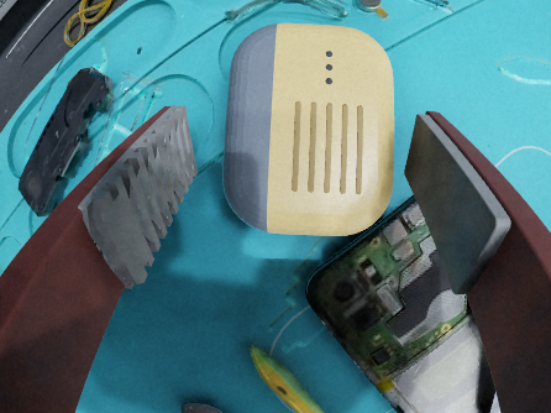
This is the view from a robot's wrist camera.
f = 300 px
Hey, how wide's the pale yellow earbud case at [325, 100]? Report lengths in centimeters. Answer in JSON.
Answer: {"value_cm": 4.4}
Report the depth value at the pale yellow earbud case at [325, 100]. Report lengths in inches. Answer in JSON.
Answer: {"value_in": 2.9}
